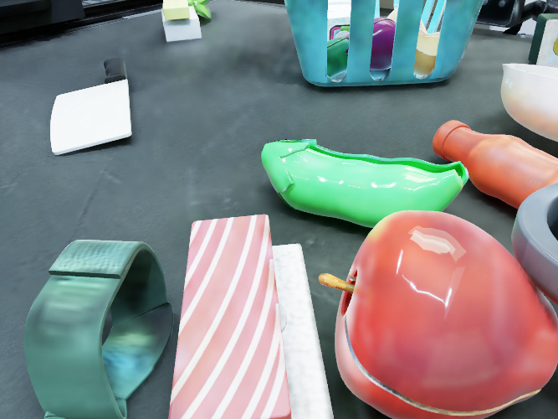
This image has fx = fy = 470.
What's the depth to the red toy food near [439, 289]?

around 9.9cm

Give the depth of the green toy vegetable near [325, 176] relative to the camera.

around 19.7cm

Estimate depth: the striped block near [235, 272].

around 13.4cm

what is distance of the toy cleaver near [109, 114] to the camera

around 31.6cm

